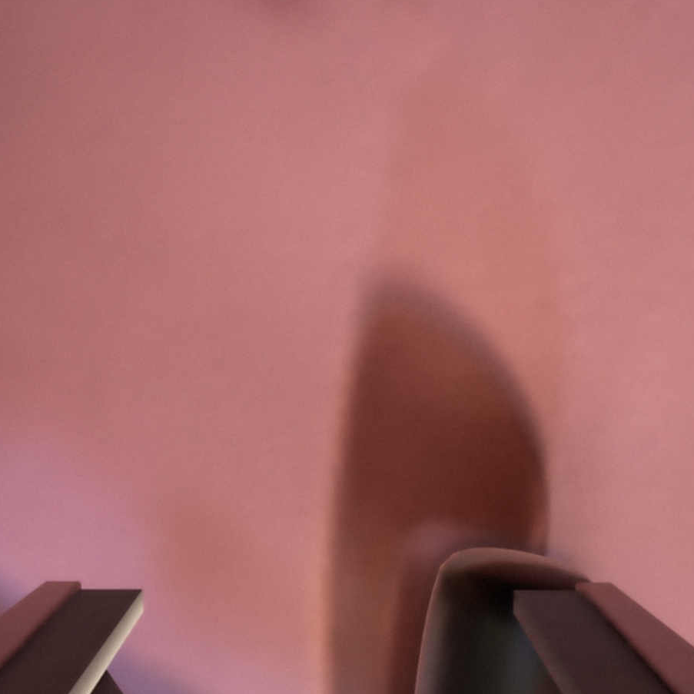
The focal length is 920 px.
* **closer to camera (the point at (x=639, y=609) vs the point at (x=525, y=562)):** The point at (x=639, y=609).
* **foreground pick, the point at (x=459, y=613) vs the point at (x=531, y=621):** The point at (x=531, y=621).
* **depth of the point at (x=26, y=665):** 8.3 centimeters.
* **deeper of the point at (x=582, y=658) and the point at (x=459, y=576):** The point at (x=459, y=576).
